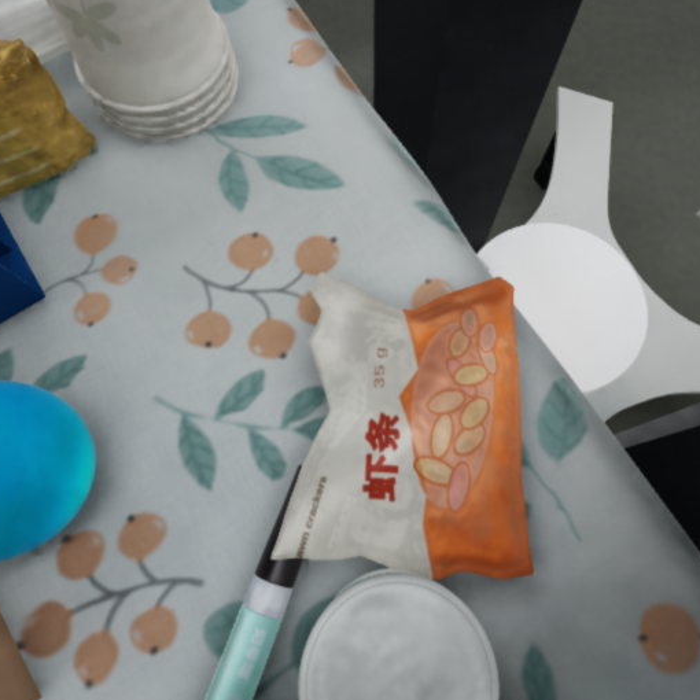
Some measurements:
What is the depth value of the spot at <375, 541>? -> Close to 19.1 centimetres.
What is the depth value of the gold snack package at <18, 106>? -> Close to 22.9 centimetres.
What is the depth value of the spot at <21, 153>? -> Close to 24.6 centimetres.
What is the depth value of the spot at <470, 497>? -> Close to 19.3 centimetres.
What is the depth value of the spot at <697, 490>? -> Close to 35.9 centimetres.
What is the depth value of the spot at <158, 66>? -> Close to 23.7 centimetres.
